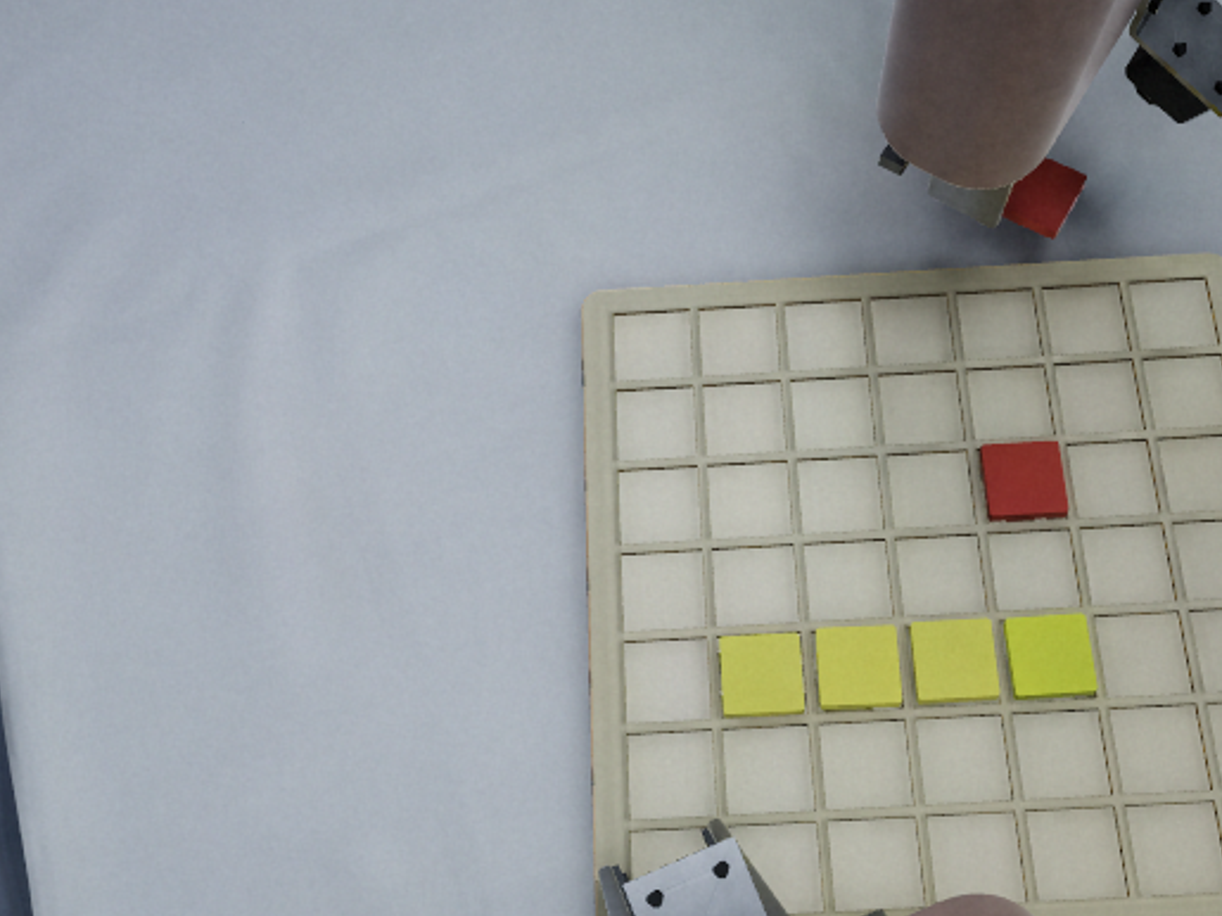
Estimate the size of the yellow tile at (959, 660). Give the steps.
True span: about 2.6 cm
Edges: (913, 664), (996, 657)
Span in pixels = sqrt((996 - 913)^2 + (664 - 657)^2) = 83 px
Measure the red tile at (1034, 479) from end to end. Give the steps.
True span: about 2.7 cm
Edges: (982, 483), (1065, 478)
Span in pixels = sqrt((1065 - 982)^2 + (483 - 478)^2) = 83 px
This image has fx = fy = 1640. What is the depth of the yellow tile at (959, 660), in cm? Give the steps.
Distance from the camera = focal length * true span / span in pixels = 1640 * 2.6 / 83 = 51.4 cm
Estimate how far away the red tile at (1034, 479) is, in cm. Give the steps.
Distance from the camera = focal length * true span / span in pixels = 1640 * 2.7 / 83 = 53.3 cm
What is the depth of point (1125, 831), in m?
0.483
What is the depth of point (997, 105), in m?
0.397
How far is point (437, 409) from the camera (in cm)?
56.1
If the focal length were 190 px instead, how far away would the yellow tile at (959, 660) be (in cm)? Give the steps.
Distance from the camera = focal length * true span / span in pixels = 190 * 2.6 / 83 = 6.0 cm
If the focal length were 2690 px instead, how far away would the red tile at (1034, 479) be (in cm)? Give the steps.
Distance from the camera = focal length * true span / span in pixels = 2690 * 2.7 / 83 = 87.5 cm
